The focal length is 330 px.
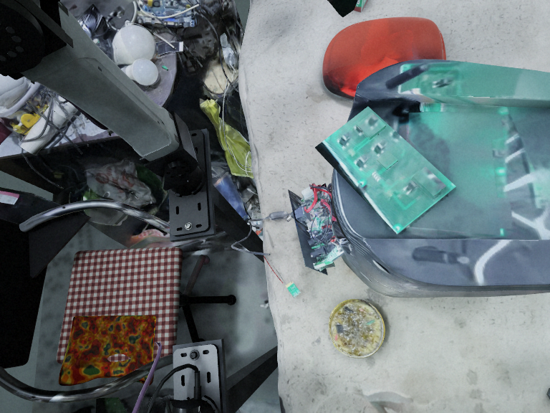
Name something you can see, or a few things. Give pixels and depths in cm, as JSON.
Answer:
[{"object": "green circuit board", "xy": [382, 173], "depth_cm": 31.2}, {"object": "mottled orange cloth", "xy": [140, 331], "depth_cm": 97.4}, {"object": "white cylinder", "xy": [31, 141], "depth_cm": 74.1}, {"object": "chair", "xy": [152, 286], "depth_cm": 101.4}, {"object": "round shallow tin", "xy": [357, 325], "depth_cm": 48.0}, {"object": "crumpled plastic bag", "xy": [109, 176], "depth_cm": 112.1}]

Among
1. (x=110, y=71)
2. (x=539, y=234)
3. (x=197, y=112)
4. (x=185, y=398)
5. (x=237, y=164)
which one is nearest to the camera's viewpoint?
(x=539, y=234)

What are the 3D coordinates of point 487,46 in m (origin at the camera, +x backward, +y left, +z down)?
(-0.614, -0.397, -0.300)

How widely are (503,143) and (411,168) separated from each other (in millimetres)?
90

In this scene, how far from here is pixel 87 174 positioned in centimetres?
108.4

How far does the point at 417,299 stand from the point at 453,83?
319 millimetres

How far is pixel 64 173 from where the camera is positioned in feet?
3.539

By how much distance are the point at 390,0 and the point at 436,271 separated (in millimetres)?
639

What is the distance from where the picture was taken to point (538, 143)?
0.305 meters

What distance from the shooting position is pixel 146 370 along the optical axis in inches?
33.44

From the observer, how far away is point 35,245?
0.947 m

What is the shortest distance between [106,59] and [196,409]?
0.394 metres

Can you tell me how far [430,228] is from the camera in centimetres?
29.6

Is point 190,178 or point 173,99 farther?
point 173,99

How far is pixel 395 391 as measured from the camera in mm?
468

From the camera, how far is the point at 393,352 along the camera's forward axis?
483 mm

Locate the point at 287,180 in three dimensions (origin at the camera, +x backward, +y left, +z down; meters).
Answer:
(-0.591, -0.023, -0.047)
